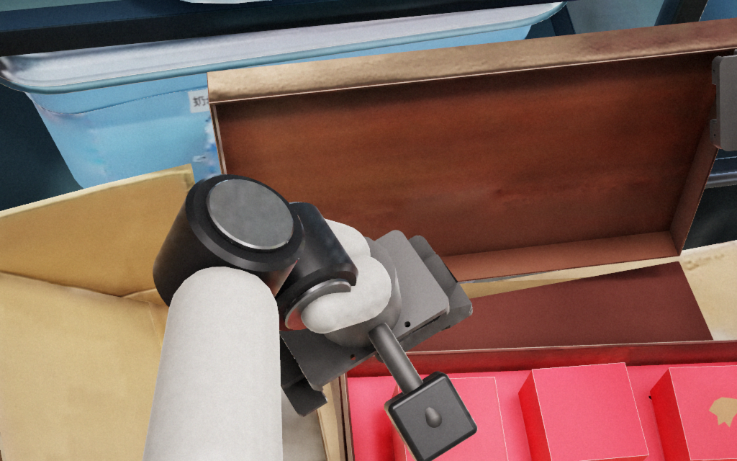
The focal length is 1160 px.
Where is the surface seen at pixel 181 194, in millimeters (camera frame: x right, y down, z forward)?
(-150, -29, 929)

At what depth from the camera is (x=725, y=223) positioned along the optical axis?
139.7 cm

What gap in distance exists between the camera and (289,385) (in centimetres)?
74.6

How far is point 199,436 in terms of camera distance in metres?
0.477

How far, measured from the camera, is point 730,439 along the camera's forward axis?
929 millimetres

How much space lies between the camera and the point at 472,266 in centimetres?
104.9

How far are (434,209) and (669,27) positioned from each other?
0.834ft

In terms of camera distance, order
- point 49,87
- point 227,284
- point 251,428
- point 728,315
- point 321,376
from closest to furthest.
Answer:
point 251,428, point 227,284, point 321,376, point 49,87, point 728,315

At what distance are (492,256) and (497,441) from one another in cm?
20.7

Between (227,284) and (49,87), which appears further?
(49,87)

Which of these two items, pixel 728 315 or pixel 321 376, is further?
pixel 728 315

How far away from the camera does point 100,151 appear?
1.036 metres

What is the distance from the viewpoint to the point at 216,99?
0.814 m

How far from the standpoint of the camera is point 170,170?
0.896 metres

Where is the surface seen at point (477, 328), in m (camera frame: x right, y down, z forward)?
(0.098, 0.088, 1.037)

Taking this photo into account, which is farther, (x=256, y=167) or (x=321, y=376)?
(x=256, y=167)

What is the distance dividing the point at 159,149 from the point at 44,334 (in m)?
0.203

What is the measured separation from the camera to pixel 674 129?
95.0 cm

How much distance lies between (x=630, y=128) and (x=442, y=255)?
8.33 inches

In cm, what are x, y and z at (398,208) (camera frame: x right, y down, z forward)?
(2.5, -1.9, 98.7)

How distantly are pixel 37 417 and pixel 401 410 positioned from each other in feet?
1.129

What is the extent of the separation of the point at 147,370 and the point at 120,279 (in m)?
0.084

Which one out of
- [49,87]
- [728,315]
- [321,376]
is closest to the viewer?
[321,376]
